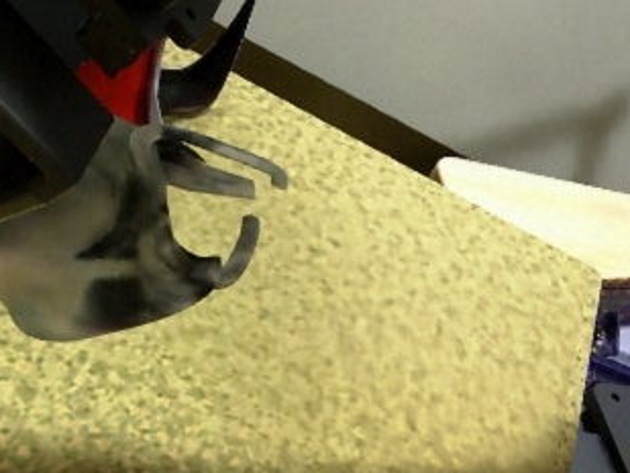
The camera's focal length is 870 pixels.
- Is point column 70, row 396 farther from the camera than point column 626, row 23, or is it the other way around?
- point column 626, row 23
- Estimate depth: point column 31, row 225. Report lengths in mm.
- 179 mm
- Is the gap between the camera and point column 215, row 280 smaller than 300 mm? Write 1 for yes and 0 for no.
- 1
